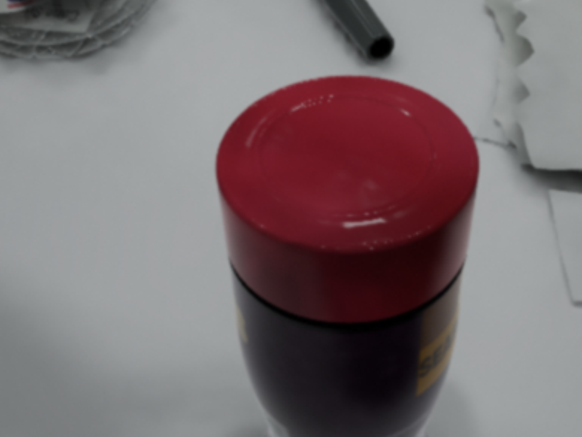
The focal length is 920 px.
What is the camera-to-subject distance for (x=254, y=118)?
182 mm

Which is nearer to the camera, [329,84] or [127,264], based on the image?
[329,84]

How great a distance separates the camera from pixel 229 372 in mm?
286

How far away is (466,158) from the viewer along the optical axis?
17.1 centimetres

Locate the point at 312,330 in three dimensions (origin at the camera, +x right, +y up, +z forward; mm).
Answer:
(4, -21, 175)

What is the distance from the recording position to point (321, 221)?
0.161m

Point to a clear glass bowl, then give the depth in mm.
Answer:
(67,8), 363 mm

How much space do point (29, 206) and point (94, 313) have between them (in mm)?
61

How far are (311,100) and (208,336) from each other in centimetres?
13.1

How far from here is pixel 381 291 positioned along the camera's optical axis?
0.543ft

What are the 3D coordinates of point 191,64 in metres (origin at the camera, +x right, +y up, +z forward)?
(-0.043, 0.067, 0.398)

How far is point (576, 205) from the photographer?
32.6cm

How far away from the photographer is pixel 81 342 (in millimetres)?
297

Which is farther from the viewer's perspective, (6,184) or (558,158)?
(6,184)

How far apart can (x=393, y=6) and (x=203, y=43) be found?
0.088 m

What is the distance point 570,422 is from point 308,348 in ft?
0.405

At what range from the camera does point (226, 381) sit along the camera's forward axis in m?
0.284
